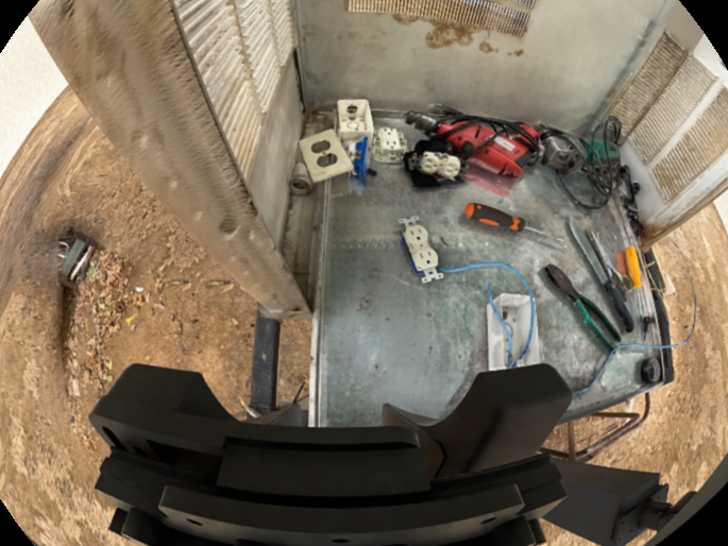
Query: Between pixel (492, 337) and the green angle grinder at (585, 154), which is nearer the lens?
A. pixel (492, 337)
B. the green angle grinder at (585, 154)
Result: A.
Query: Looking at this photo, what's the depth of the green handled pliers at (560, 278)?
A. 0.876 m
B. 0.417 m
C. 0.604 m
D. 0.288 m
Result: B.
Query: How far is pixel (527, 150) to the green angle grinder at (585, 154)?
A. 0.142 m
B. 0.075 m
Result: A.
